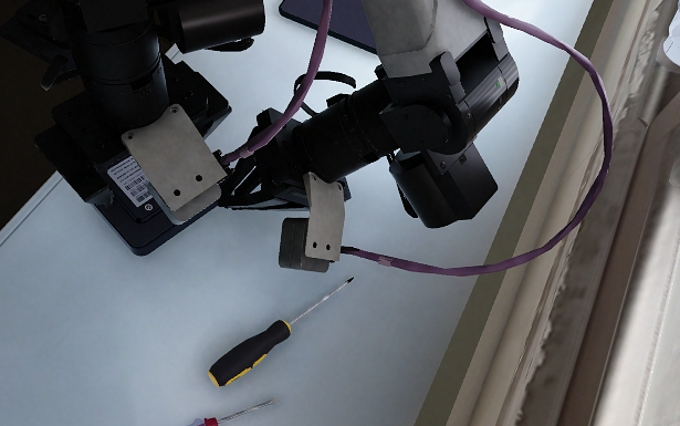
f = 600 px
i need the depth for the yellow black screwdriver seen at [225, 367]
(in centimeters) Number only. 48.0
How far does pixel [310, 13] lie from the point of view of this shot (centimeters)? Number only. 70.1
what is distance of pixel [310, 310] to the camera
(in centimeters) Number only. 52.7
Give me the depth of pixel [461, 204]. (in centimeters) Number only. 47.0
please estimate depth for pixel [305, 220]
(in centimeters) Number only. 47.3
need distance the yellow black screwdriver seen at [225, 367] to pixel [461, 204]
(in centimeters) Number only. 22.8
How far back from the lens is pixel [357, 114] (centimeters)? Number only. 46.3
